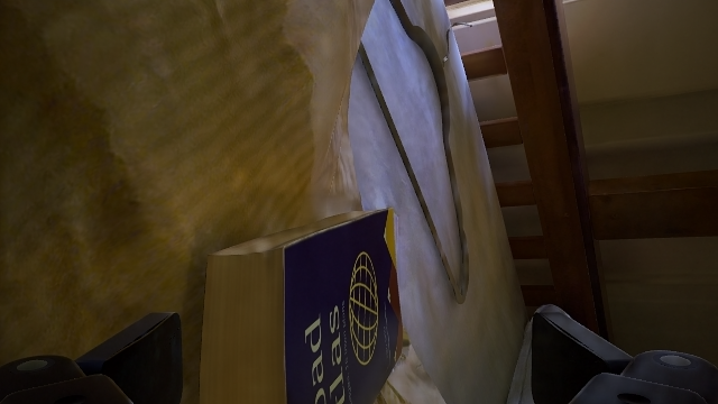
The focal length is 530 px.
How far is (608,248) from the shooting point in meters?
0.878

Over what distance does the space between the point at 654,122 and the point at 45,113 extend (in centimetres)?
76.6

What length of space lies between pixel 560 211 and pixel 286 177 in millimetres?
594

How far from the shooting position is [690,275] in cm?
85.1

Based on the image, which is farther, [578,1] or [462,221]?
[578,1]

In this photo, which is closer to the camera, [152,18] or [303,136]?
[152,18]

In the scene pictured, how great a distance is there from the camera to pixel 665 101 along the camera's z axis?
2.325 feet

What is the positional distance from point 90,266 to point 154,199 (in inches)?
1.25

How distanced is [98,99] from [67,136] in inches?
0.57

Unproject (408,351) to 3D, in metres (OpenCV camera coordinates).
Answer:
(0.041, 0.122, 0.432)

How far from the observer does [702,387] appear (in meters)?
0.069

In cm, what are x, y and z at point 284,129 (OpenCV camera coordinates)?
(-3.3, -3.2, 23.3)

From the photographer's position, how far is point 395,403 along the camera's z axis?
354 millimetres

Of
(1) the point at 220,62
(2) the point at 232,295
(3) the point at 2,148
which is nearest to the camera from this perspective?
(3) the point at 2,148

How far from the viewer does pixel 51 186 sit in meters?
0.160

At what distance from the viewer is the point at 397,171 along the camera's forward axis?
1.492 feet

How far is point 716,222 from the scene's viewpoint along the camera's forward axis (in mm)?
660

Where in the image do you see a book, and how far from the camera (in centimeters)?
[320, 337], 20.5 centimeters

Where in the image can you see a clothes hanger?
(441, 85)
